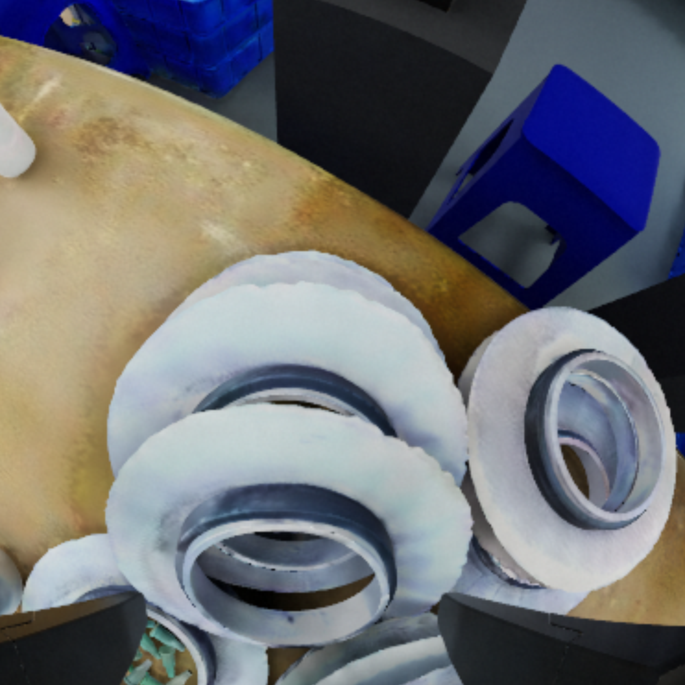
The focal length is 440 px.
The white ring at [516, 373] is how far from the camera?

Maybe 0.149 m.

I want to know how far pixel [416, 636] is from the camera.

The camera is 0.132 m from pixel [416, 636].

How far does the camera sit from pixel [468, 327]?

About 0.174 m from the camera.

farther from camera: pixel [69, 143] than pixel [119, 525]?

yes

